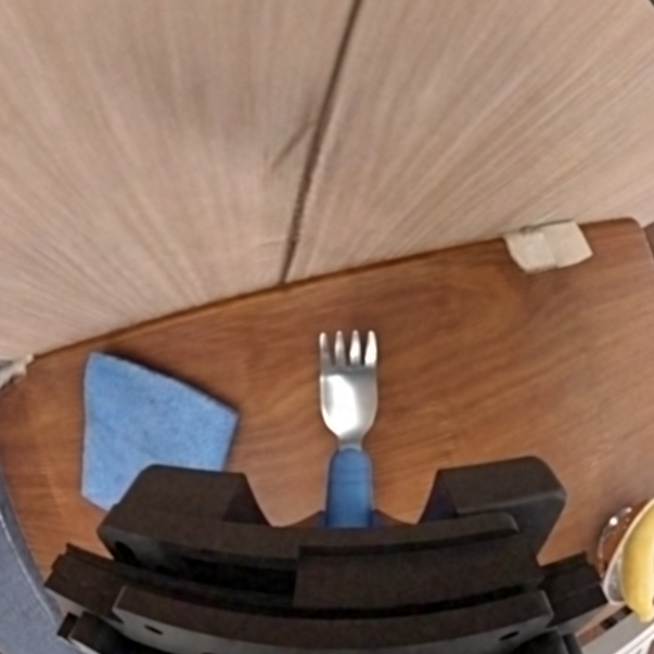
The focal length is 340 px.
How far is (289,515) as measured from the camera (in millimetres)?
185

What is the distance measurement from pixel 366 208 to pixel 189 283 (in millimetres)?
100

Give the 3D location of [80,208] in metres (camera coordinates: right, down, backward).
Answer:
(-0.074, -0.035, -0.078)

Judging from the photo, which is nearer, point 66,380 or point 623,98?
point 623,98

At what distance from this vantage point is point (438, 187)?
0.123 m

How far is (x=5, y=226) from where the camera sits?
67 millimetres

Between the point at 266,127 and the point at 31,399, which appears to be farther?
the point at 31,399

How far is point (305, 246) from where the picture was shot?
0.523 feet

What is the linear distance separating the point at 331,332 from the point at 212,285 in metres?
0.074

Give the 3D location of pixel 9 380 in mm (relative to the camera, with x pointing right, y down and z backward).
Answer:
(-282, 49, -202)

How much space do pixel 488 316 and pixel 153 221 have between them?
18.7 cm

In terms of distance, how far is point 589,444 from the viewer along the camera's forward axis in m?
0.178

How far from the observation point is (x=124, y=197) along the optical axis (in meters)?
0.082

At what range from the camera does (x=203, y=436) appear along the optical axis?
184 millimetres

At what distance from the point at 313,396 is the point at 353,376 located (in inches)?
1.92

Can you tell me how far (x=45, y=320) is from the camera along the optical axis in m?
0.151

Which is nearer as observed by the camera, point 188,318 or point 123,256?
point 123,256

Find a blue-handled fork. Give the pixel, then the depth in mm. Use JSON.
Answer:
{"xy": [349, 409], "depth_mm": 147}
